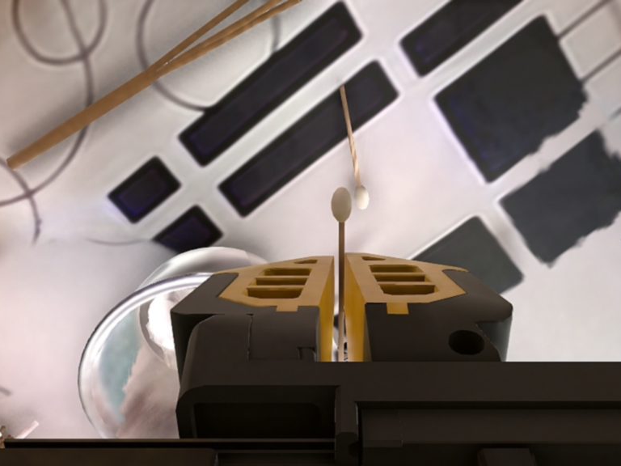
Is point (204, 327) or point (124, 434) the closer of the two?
point (204, 327)

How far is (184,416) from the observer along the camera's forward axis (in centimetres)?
10.2

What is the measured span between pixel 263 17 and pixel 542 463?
6.16 inches

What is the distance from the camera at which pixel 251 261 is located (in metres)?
0.243

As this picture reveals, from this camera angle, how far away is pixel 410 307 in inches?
4.82

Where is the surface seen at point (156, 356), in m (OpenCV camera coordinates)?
(-0.058, 0.047, 0.274)

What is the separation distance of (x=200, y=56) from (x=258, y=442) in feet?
0.475

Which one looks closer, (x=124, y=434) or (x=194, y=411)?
(x=194, y=411)

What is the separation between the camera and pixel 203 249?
25.3 centimetres

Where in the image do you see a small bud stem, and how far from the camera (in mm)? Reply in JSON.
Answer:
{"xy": [341, 213], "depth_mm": 171}

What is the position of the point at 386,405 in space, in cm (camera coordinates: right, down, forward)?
(1.0, 2.3, 9.6)

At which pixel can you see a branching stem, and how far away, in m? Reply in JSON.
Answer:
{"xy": [122, 91], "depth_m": 0.220}

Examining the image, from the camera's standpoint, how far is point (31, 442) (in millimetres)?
99

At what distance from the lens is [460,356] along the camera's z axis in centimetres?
11.1

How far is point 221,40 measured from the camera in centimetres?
21.3

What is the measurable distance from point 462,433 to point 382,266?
7.3 centimetres

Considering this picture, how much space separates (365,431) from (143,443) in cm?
3.0

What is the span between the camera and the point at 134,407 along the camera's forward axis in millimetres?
256

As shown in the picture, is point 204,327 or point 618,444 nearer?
point 618,444
